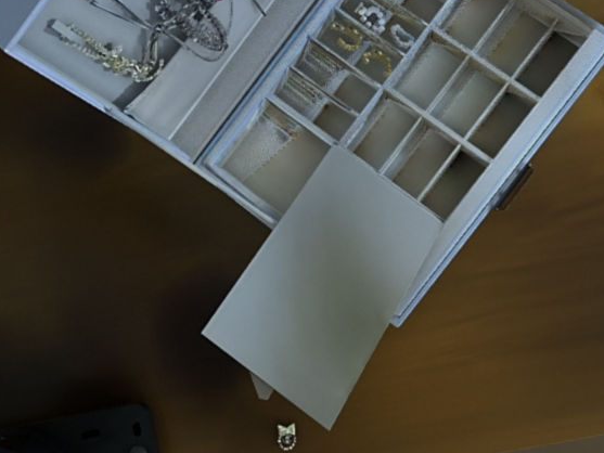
Measured from the camera, the gold beaded necklace @ (125, 64) is 40.8 centimetres away.
The segment joining the gold beaded necklace @ (125, 64) and the surface at (268, 143) has a length of 12.6 centimetres.
As far as I can tell, the surface at (299, 74) is 47.8 centimetres from the camera.
From the lens, the surface at (270, 68) is about 48.0 centimetres away.
From where the picture was taken, the surface at (479, 146) is about 48.1 centimetres away.
In camera coordinates, the surface at (268, 143) has a depth of 50.0 centimetres.
